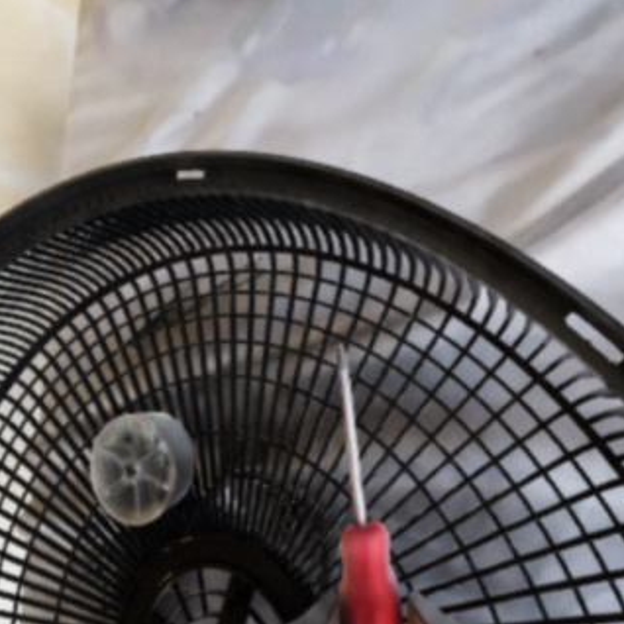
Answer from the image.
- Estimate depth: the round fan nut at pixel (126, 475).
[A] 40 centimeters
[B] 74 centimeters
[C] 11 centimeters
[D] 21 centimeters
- D
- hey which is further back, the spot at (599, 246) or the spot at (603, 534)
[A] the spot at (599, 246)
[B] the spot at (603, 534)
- A
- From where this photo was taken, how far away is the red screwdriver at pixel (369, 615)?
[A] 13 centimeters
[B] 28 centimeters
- A
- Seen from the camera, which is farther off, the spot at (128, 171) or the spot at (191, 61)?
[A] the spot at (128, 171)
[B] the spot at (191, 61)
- B
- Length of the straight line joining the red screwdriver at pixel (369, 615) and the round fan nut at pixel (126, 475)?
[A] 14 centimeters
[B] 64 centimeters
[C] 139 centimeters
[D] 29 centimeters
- A
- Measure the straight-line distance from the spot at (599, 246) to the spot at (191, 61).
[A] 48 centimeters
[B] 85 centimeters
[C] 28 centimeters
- C
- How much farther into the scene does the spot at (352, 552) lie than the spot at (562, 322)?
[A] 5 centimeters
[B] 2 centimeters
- A
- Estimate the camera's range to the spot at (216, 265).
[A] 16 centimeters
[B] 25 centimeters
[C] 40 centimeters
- B
